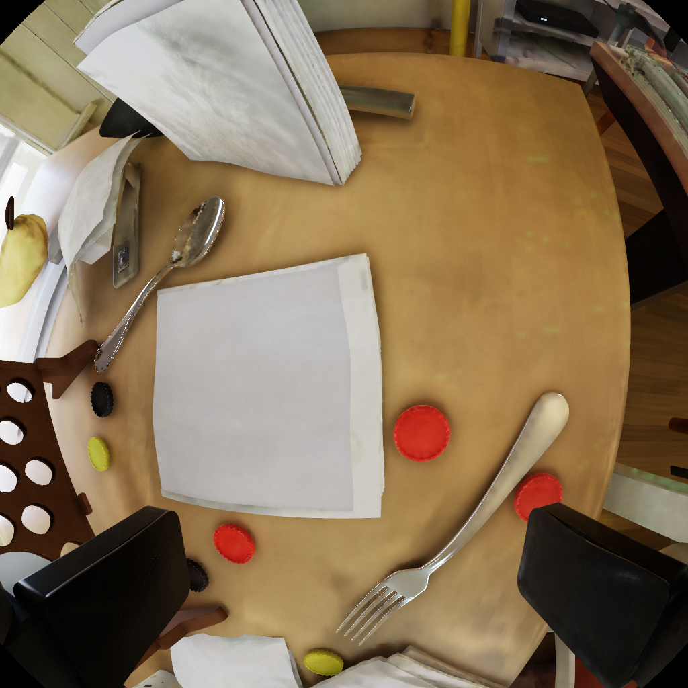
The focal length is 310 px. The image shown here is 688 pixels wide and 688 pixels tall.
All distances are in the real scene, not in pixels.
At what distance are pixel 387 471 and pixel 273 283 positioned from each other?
0.435 ft

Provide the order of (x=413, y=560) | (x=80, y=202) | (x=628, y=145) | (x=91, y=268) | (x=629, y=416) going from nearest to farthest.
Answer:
(x=413, y=560), (x=80, y=202), (x=91, y=268), (x=629, y=416), (x=628, y=145)

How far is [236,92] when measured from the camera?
12.1 centimetres

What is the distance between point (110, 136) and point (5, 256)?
0.21 m

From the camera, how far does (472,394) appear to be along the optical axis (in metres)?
0.17

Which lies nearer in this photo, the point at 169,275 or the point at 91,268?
the point at 169,275

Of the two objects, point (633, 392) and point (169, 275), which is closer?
point (169, 275)

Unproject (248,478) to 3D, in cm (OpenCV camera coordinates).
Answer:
(-6.2, 8.7, 18.4)

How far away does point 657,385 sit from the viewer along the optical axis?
714 mm

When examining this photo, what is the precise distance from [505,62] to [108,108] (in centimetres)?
144.5

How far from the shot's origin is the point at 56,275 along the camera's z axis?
9.80 inches

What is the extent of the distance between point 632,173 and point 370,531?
5.265 feet

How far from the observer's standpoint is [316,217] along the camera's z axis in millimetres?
198

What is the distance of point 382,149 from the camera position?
0.20 m

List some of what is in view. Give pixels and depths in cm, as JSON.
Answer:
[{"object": "white folded napkin", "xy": [261, 400], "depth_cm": 18.7}, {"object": "silver spoon", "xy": [205, 230], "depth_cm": 21.0}, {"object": "silver fork", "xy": [514, 468], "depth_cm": 15.2}, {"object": "brown game rack", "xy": [39, 442], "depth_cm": 15.6}, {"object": "yellow disc", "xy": [317, 658], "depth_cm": 15.6}]

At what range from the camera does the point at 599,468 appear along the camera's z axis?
0.471 ft

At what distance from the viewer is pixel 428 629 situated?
0.15m

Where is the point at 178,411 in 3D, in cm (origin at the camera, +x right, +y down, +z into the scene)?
(-11.7, 4.8, 19.7)
